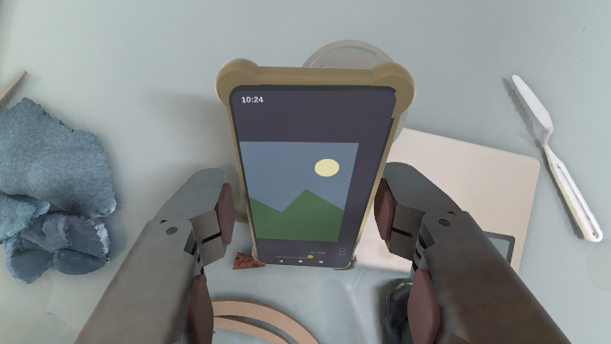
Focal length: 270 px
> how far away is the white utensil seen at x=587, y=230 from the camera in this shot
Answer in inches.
About 11.1 in.
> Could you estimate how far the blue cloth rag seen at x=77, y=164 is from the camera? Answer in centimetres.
About 17.7 cm.
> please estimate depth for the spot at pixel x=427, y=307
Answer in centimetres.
About 9.6 cm.
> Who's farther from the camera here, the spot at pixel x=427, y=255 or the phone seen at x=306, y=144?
The phone seen at x=306, y=144.
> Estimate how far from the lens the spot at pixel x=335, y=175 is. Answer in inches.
About 5.6 in.
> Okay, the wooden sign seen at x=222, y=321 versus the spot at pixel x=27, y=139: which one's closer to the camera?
The spot at pixel x=27, y=139.
